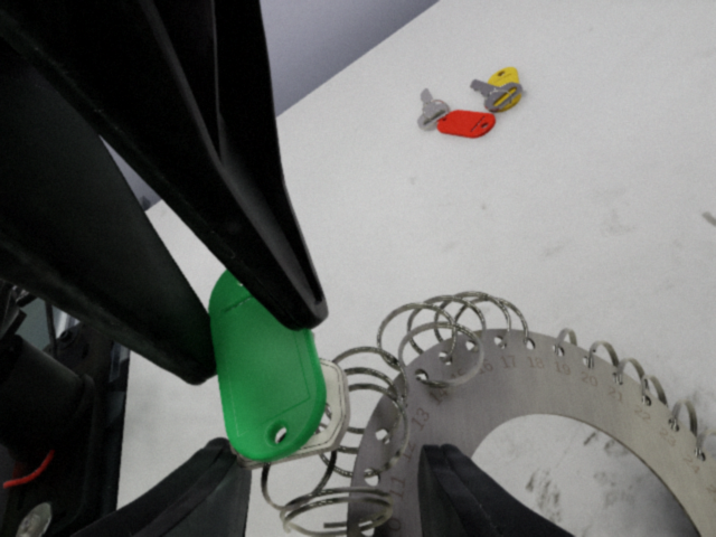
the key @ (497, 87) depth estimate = 46.1 cm
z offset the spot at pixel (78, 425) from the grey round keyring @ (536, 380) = 25.0 cm
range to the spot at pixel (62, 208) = 12.0 cm
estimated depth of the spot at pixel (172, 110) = 9.6 cm
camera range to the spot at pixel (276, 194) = 13.7 cm
